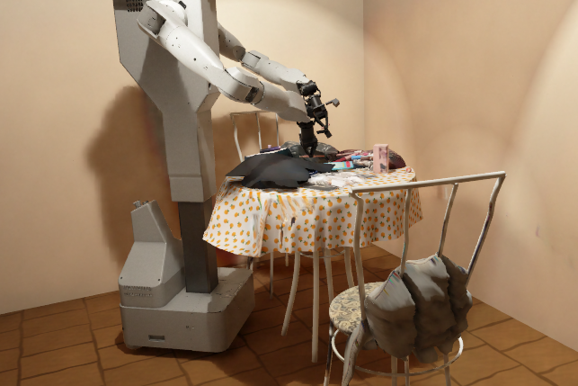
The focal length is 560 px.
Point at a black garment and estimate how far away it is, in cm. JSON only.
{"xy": [270, 166], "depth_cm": 221.9}
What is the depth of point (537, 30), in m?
2.37
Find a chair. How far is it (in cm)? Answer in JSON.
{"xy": [342, 318], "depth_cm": 180.1}
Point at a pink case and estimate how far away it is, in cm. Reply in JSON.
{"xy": [377, 166], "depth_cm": 233.5}
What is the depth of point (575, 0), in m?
2.19
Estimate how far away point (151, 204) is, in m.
2.57
